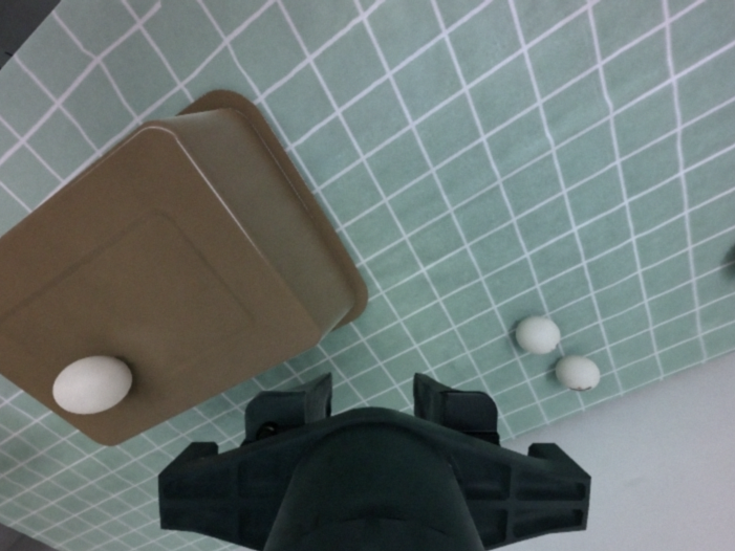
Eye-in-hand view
You're looking through the wrist camera. How would you move to aim straight at the brown box seen at (175, 282)?

134 mm left, 71 mm up

You're looking through the wrist camera. How would you move to aim straight at the spot at pixel (622, 211)?

237 mm right, 135 mm up

You're looking through the wrist camera. How would you move to aim straight at the spot at pixel (682, 194)?

288 mm right, 150 mm up

You're looking through the wrist camera. How would you move to aim straight at the spot at pixel (255, 310)?

82 mm left, 51 mm up

I want to know how far the brown box seen at (175, 282) is from the camera.

188 mm

